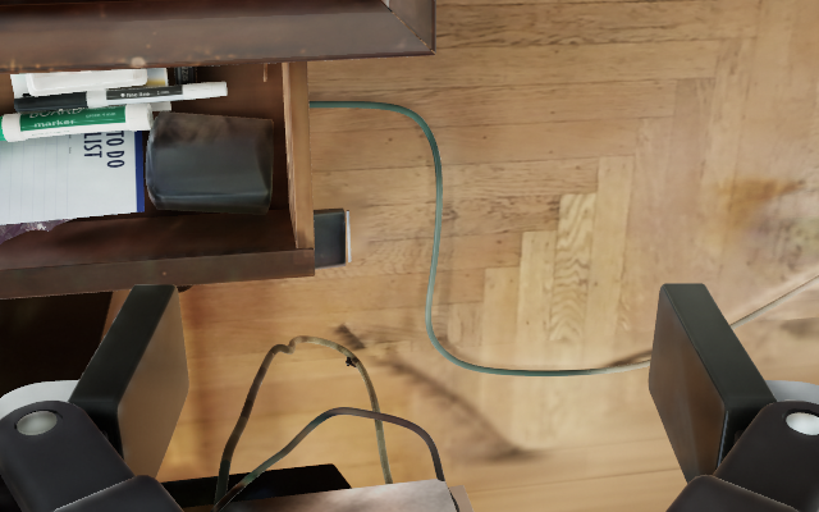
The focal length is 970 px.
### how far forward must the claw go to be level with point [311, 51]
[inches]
Still 14.3 in.

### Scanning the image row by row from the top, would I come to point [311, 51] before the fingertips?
Yes.

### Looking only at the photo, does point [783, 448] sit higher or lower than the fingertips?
Point [783, 448] is lower in the photo.

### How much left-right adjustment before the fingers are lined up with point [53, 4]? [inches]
Around 7.4 in left.

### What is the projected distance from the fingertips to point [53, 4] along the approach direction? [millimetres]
361 mm forward.

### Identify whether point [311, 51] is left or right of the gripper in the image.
Left, I think.

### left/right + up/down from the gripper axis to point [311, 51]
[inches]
Shift 2.1 in left and 1.6 in down.

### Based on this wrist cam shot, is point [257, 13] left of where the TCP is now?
Yes

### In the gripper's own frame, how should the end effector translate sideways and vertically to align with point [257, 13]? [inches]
Move 3.3 in left and 0.8 in down.

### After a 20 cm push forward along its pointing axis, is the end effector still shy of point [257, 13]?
Yes

